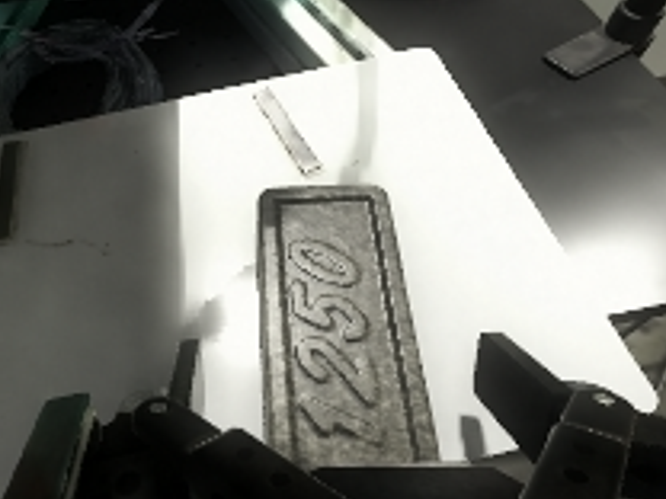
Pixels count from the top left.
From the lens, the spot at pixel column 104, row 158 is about 22.8 cm away.
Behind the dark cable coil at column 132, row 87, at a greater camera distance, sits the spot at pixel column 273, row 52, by 4.6 cm.
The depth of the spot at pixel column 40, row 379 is 17.0 cm.
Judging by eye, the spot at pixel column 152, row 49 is 35.0 cm from the camera.
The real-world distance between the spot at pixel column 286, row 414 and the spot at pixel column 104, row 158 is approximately 15.6 cm.
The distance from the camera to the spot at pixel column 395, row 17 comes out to 40.9 cm.
